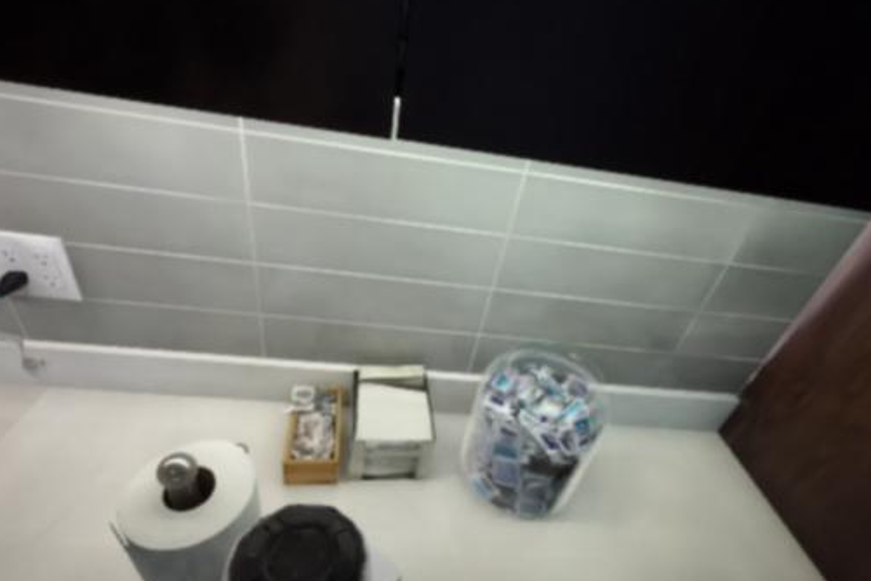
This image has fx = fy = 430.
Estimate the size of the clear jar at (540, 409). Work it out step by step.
Real size ≈ 30.4 cm
Edges: (491, 509), (571, 349)
Size in pixels = √((571 - 491)² + (509 - 349)²) = 179 px
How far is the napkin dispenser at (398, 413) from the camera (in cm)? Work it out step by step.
Real size ≈ 12.4 cm
Edges: (358, 413), (428, 413)
Size in pixels = 428 - 358 = 70 px
Depth = focal length × real size / size in pixels = 430 × 12.4 / 70 = 76.2 cm
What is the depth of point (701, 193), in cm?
68.8
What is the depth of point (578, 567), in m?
0.698
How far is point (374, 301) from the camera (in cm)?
77.3
